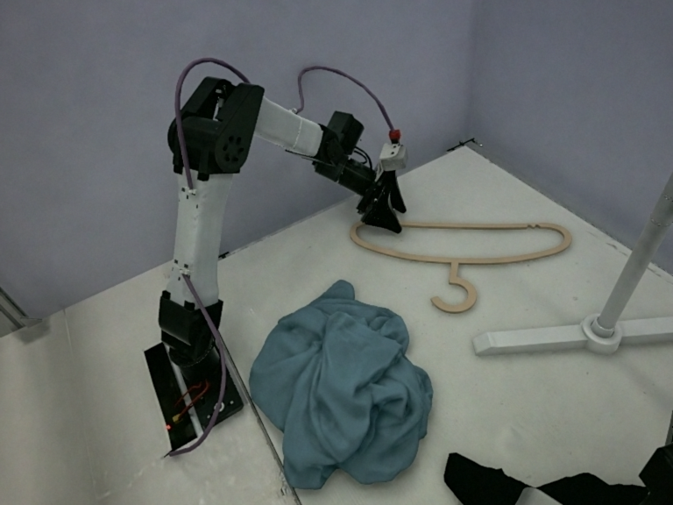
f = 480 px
Measured in 3D, the distance from the clothes rack at (591, 333) to the beige hanger at (453, 274) is two hundred thirty-nine millimetres.
Measured in 3D, the distance from point (491, 321) to point (119, 490) is six hundred fifteen millimetres.
Measured in 3D, the distance from point (565, 285) to point (349, 210) is four hundred fifty-two millimetres.
Measured in 3D, the distance from point (491, 401) to point (554, 488) is one hundred fifty-three millimetres.
The beige hanger at (453, 274) is at a depth of eight hundred sixty-six millimetres.
The depth at the clothes rack at (591, 333) is seven hundred nineteen millimetres.
The distance from the camera to point (349, 210) is one thousand forty-five millimetres.
